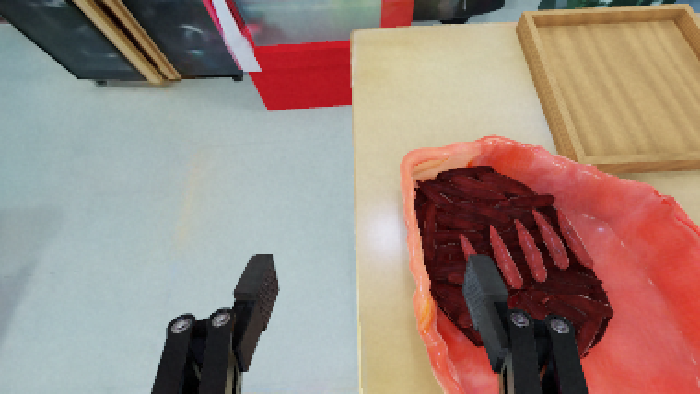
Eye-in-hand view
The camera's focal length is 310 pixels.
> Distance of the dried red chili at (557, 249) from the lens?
about 0.238 m
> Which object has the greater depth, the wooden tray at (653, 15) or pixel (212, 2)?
pixel (212, 2)
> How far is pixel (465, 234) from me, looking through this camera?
about 0.257 m
